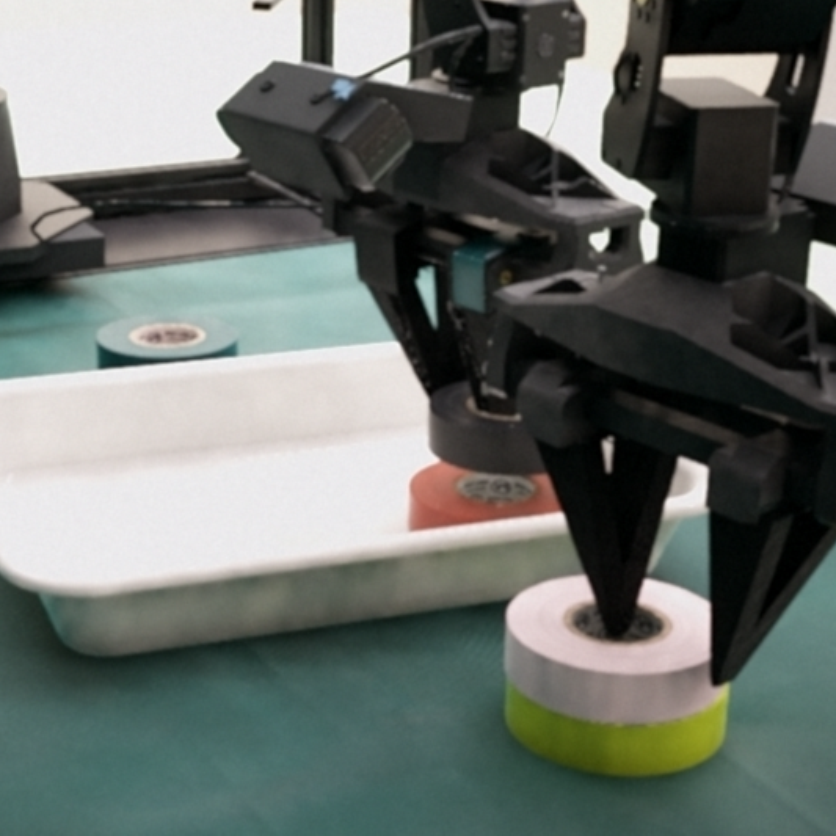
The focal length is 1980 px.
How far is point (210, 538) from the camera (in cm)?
83.4
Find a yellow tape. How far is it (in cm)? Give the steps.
Pixel: (683, 739)
Edges: (506, 724), (724, 731)
Apparent size = sqrt((724 - 506)^2 + (731 - 724)^2) = 218 px
Actual size: about 7.4 cm
Distance from the camera = focal length * actual size / apparent size = 1980 * 7.4 / 218 = 67.2 cm
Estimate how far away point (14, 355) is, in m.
1.07
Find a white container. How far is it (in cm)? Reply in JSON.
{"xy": [317, 458], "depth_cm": 92.4}
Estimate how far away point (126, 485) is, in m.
0.89
